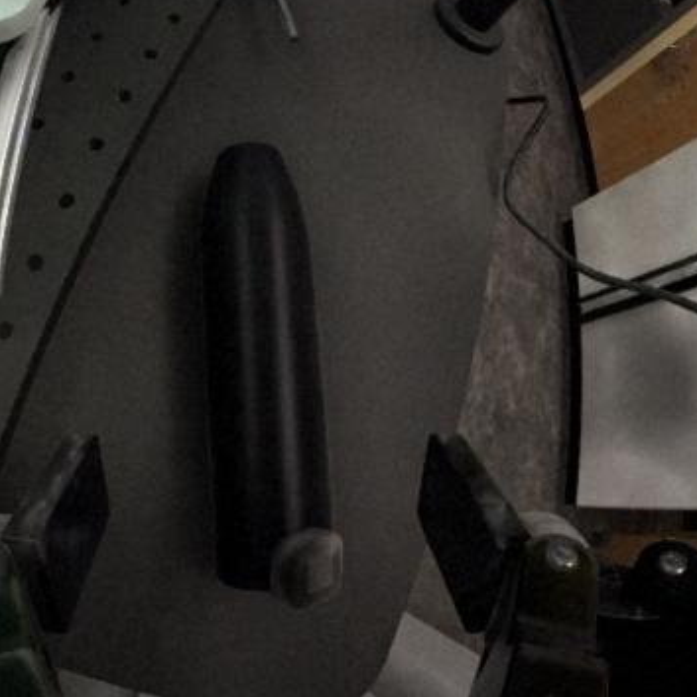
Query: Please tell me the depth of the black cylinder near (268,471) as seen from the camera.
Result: 14.9 cm
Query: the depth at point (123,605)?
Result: 15.7 cm
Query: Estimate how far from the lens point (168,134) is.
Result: 19.5 cm
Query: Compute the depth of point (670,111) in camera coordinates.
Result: 127.8 cm
